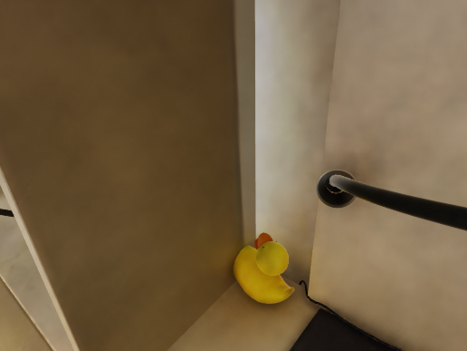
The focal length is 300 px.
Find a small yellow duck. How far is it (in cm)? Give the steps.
Pixel: (268, 284)
Edges: (245, 246), (287, 297)
Size in the image = √((287 - 245)² + (297 - 246)²) = 66 px
Actual size ≈ 7.9 cm
Depth = focal length × actual size / size in the image = 300 × 7.9 / 66 = 35.9 cm
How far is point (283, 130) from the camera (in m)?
0.356
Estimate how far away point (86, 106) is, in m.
0.193
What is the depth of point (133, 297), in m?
0.269
